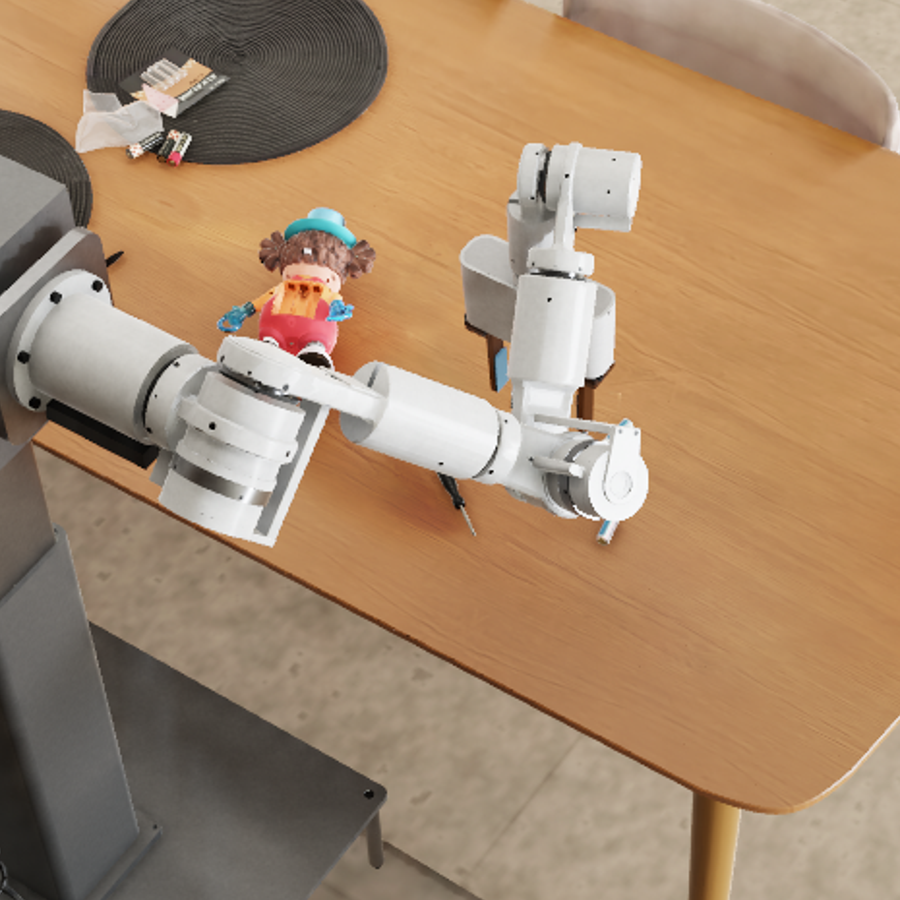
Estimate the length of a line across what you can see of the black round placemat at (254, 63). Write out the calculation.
Real size ~ 38.9 cm
Endpoints: (87, 63), (388, 63)
Apparent size = 388 - 87 = 301 px
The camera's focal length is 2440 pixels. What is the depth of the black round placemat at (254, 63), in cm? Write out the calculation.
Depth = focal length * real size / apparent size = 2440 * 38.9 / 301 = 315.3 cm
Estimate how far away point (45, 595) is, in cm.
252.6
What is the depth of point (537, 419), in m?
2.22
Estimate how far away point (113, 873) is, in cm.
291.1
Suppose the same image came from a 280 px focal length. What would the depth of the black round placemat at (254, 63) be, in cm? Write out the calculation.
Depth = focal length * real size / apparent size = 280 * 38.9 / 301 = 36.2 cm
